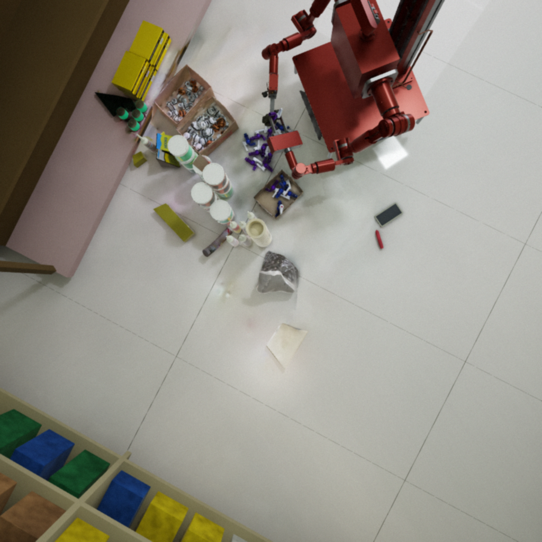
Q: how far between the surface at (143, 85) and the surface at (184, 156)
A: Somewhere around 0.58 m.
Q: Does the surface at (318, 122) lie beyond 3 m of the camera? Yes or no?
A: No
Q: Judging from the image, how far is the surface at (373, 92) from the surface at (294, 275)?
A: ~1.04 m
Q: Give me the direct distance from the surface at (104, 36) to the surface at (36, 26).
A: Roughly 0.66 m.
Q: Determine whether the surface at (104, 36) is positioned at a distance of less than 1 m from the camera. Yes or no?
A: No
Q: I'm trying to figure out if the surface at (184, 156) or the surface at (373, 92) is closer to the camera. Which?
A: The surface at (373, 92) is closest.
